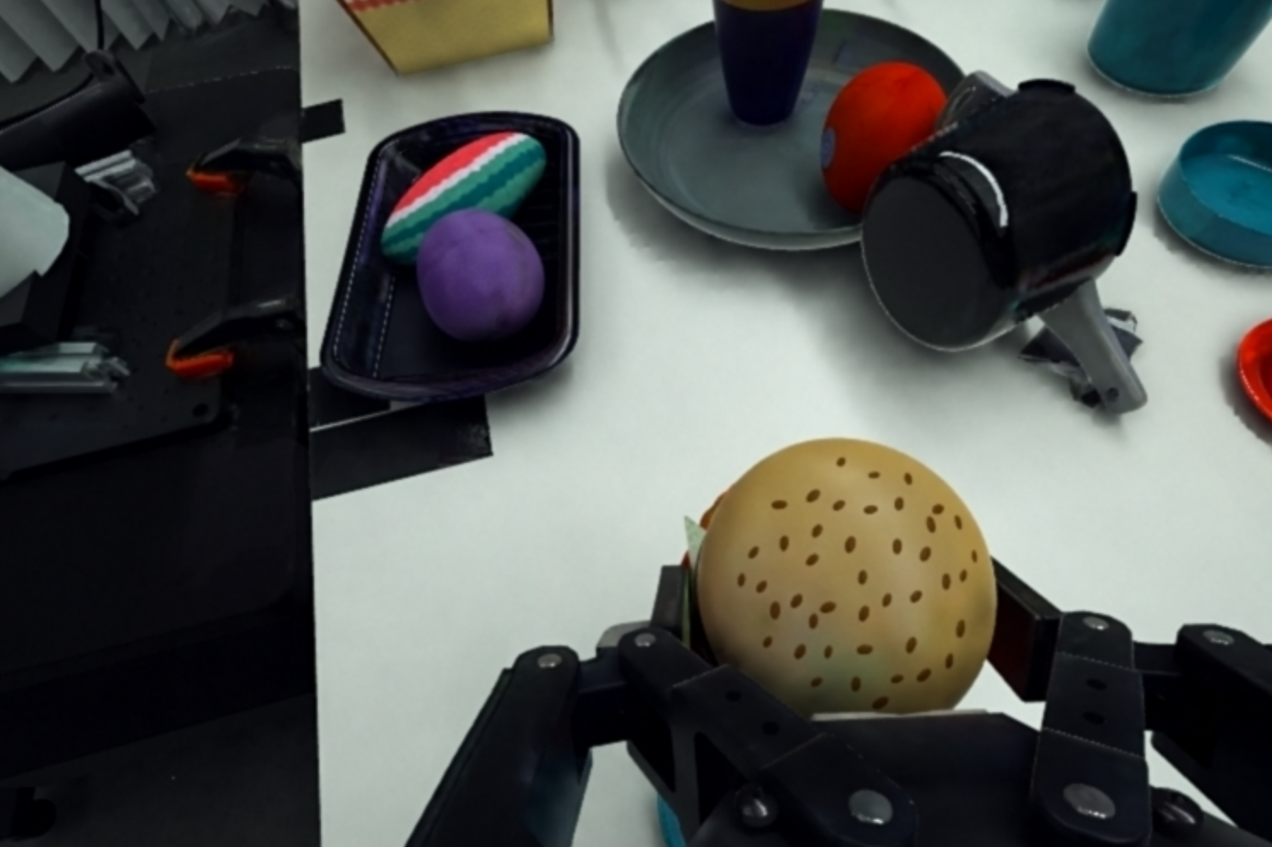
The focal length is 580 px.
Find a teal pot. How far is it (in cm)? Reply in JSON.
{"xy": [1143, 41], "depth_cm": 42.3}
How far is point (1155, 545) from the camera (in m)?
0.301
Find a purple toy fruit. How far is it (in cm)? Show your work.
Pixel: (490, 286)
Edges: (458, 210), (501, 339)
Apparent size = sqrt((501 - 458)**2 + (339 - 210)**2) = 136 px
Physical size ~ 7.6 cm
Depth = focal length * physical size / apparent size = 580 * 7.6 / 136 = 32.4 cm
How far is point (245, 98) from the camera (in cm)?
59.0
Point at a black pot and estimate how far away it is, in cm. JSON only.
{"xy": [992, 250], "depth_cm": 26.9}
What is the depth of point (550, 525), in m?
0.321
